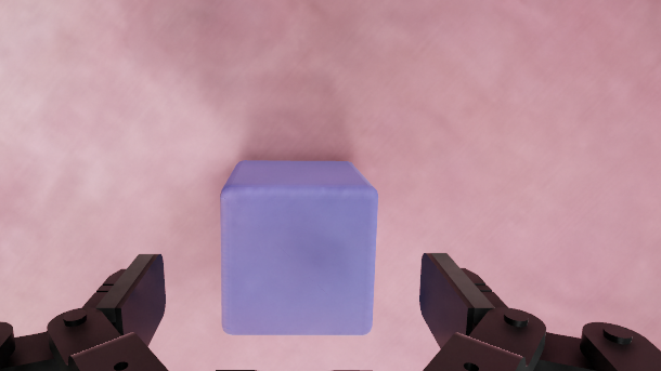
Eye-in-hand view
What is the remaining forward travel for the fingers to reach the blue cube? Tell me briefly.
4.0 cm ahead.
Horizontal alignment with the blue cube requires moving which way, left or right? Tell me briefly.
Looks like right.
